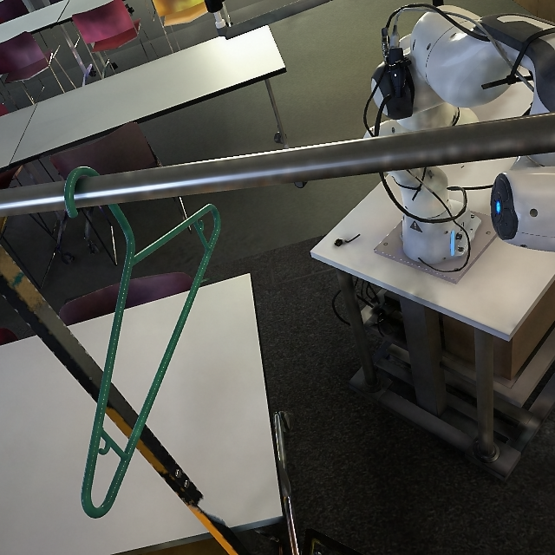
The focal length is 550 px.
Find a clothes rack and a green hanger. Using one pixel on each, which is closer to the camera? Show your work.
Clothes rack: pixel (398, 150), depth ≈ 37.5 cm
Green hanger: pixel (127, 229), depth ≈ 54.5 cm
Depths: 37.5 < 54.5
Closer to the camera: clothes rack
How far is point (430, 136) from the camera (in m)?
0.369
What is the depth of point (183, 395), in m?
1.402
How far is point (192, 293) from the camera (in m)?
0.666
